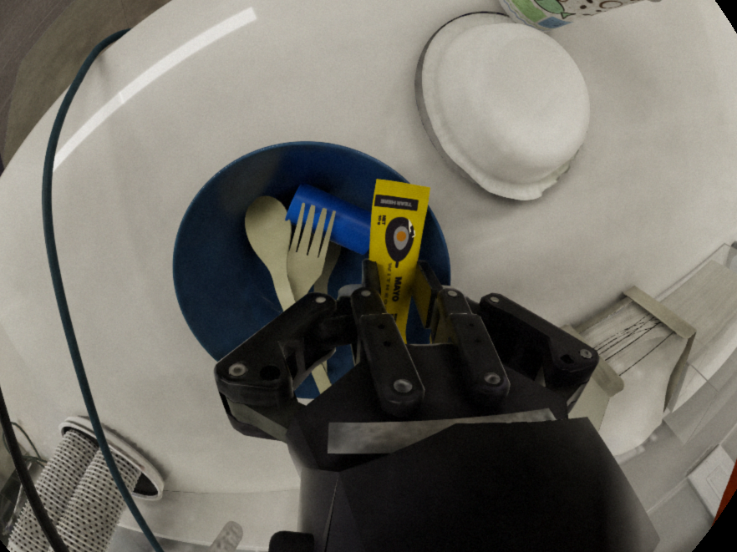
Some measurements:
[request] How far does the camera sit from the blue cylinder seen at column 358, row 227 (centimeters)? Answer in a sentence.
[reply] The blue cylinder seen at column 358, row 227 has a depth from the camera of 20.0 centimeters.
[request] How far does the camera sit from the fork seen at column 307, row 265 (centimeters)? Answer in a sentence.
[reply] The fork seen at column 307, row 265 has a depth from the camera of 19.9 centimeters.
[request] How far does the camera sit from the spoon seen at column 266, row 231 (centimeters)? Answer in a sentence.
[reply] The spoon seen at column 266, row 231 has a depth from the camera of 20.8 centimeters.
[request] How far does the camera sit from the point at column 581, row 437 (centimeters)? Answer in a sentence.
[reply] The point at column 581, row 437 has a depth from the camera of 4.0 centimeters.
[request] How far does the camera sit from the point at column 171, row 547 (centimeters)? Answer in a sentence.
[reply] The point at column 171, row 547 has a depth from the camera of 30.8 centimeters.
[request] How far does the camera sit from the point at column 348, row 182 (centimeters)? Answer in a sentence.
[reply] The point at column 348, row 182 has a depth from the camera of 19.5 centimeters.
